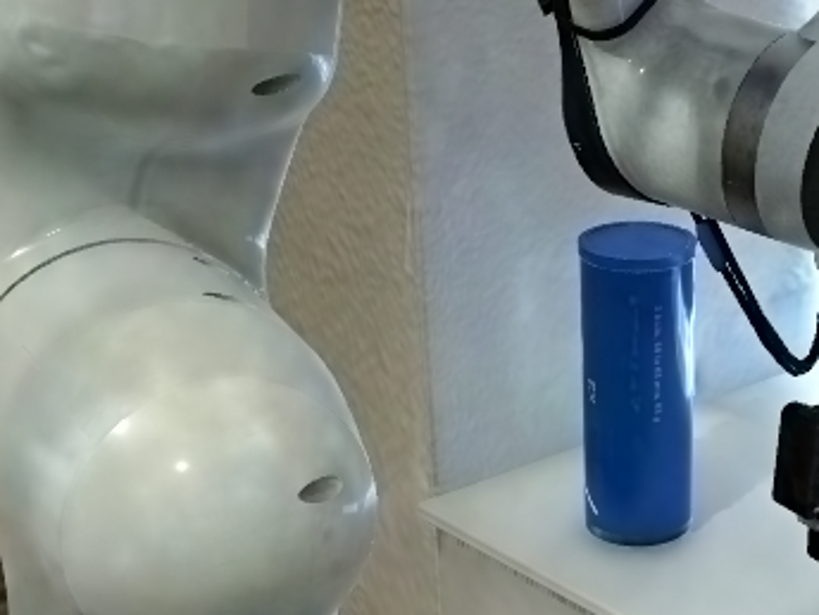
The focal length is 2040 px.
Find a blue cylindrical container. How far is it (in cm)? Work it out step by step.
Location: (615, 361)
Edge pixels: (583, 401), (692, 401)
Size in pixels = 692 - 583 = 109 px
Actual size: about 7.2 cm
Depth = focal length * actual size / size in pixels = 2040 * 7.2 / 109 = 134.8 cm
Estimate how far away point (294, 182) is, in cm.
145.9
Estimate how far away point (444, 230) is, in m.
1.38
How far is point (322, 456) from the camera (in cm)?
58.7
